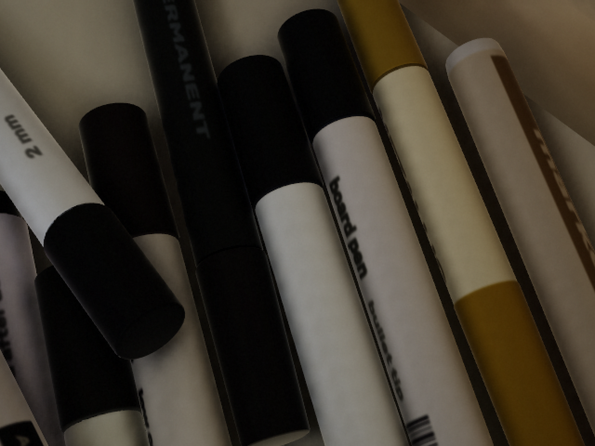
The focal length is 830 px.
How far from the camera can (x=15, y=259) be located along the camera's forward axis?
7.10 inches

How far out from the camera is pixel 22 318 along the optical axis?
0.573 feet

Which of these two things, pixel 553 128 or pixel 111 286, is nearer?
pixel 111 286

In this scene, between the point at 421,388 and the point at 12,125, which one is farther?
the point at 12,125

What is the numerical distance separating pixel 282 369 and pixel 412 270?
0.107 feet

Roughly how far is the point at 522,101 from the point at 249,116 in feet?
0.196

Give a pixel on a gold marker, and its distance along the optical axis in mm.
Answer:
[464, 215], 170 mm

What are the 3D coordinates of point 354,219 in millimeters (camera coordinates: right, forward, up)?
(12, 173, 1)

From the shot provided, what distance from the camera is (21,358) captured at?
0.170 metres

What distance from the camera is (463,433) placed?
0.504 ft

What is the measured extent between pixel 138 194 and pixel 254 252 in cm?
2.8

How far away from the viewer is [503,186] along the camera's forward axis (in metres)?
0.174

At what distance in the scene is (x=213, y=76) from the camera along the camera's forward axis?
0.195 m

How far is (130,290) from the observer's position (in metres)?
0.154

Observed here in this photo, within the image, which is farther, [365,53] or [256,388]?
[365,53]

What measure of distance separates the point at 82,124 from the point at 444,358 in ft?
0.317

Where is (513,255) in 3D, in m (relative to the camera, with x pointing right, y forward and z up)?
(0.047, 0.180, -0.007)

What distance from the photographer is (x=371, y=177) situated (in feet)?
0.572

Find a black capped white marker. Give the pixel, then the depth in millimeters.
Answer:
(367, 214), 171 millimeters
